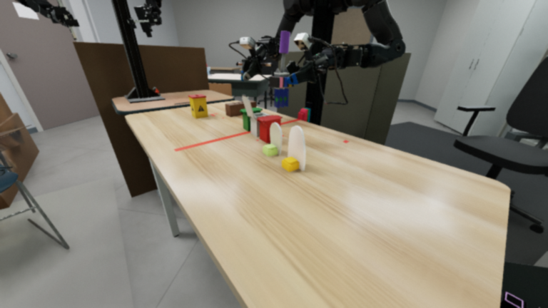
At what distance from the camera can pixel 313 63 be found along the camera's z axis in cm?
54.5

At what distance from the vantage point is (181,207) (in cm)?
38.0

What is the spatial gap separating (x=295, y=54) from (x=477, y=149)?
4.715 ft

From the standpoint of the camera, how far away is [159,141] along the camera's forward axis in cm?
63.7

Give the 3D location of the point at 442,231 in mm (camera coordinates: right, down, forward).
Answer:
(279, 128, 324)

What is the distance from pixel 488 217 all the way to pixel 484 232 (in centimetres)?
5.5

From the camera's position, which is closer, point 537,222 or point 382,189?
point 382,189

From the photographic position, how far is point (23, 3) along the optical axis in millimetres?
876

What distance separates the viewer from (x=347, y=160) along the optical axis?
0.546 m

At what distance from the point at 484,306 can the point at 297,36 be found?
63.4 cm

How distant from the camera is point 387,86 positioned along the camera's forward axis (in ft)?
4.186

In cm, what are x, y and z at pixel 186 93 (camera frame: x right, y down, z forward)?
(-62.1, -42.8, 138.9)

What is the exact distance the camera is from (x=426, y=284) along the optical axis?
0.810ft

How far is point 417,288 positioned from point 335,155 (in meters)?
0.369

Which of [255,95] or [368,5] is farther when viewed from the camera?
[255,95]

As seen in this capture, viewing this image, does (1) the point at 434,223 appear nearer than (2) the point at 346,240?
No

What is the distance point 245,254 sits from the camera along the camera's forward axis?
0.280 m
